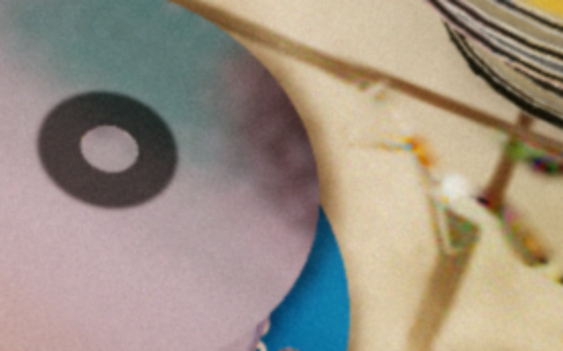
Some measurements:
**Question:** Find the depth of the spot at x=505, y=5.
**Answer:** approximately 5.7 inches

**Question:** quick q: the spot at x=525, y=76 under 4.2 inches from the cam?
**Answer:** nope

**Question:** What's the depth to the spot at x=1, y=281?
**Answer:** approximately 5.2 inches

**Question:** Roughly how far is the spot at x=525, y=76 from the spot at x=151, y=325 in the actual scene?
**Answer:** approximately 5.1 inches

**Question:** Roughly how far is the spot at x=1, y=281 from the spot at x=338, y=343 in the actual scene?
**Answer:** approximately 3.4 inches

